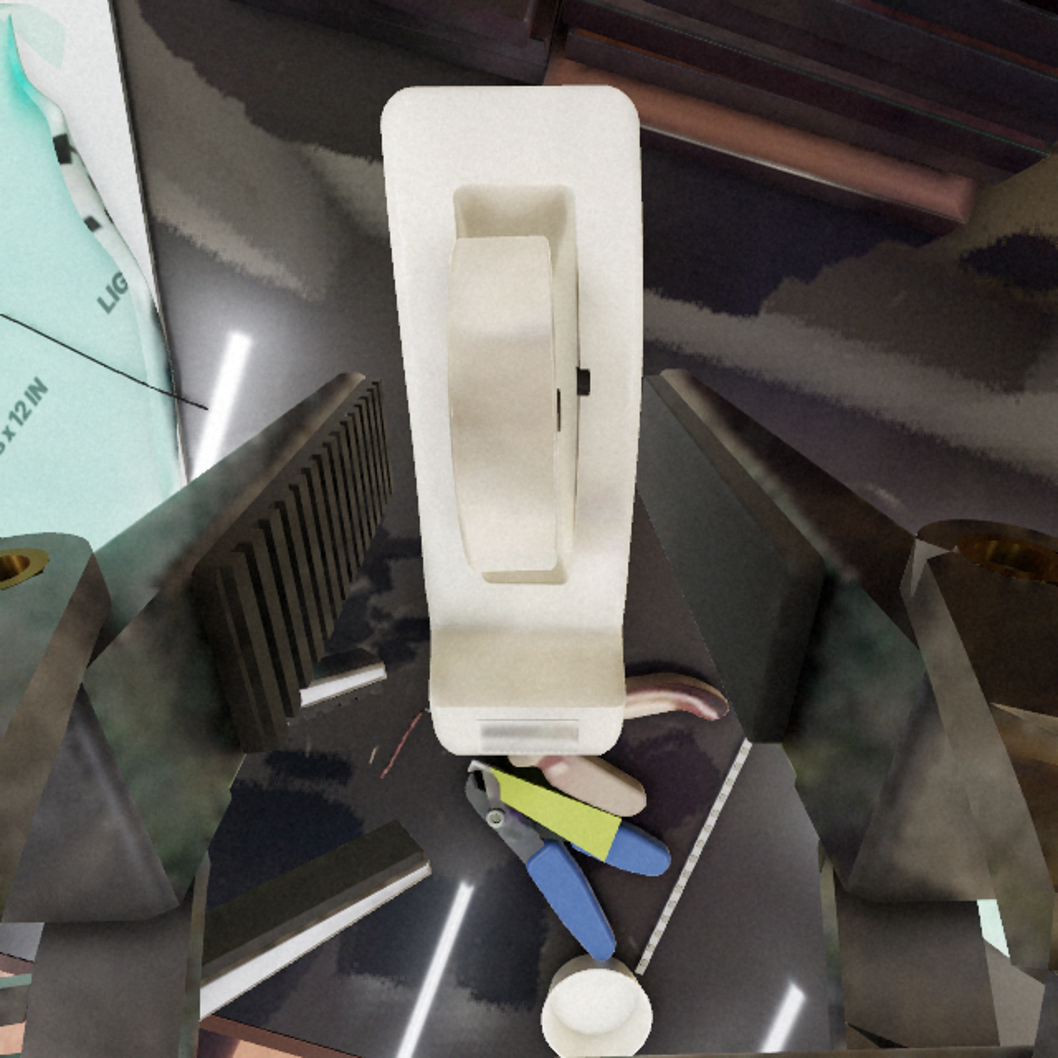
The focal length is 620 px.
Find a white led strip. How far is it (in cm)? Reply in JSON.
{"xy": [734, 766], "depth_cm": 28.6}
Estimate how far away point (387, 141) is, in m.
0.15
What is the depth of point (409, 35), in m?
0.24
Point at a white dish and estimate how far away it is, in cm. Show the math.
Position in the image: (582, 1010)
Opposite edges: (544, 1005), (650, 1005)
Apparent size = 650 - 544 = 106 px
Actual size ≈ 5.0 cm
Distance from the camera = focal length * actual size / apparent size = 620 * 5.0 / 106 = 29.2 cm
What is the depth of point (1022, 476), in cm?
27.4
